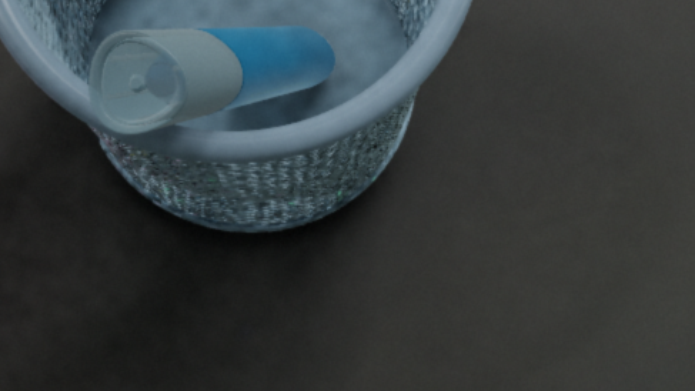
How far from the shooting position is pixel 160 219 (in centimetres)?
31.9

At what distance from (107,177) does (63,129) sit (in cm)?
1.6

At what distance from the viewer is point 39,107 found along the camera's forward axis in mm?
322

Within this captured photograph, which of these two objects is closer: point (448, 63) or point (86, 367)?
point (86, 367)

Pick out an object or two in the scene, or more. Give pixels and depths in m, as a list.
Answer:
- blue cup (304,183): 0.270 m
- blue marker (276,64): 0.253 m

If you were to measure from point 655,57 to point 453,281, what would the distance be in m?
0.080

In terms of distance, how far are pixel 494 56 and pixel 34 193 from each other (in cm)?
11.9

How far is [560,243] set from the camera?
324 millimetres

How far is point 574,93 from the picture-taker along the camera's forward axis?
1.090ft

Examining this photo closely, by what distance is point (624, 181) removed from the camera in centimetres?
32.9

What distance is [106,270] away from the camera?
1.035ft

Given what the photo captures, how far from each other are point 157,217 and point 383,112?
0.109 metres

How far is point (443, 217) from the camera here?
32.4 cm

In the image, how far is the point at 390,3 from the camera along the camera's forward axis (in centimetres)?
33.0

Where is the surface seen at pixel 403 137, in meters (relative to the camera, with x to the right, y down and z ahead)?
(0.014, -0.014, 0.327)

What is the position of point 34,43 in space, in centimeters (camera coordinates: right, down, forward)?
(-5.3, -2.6, 22.3)
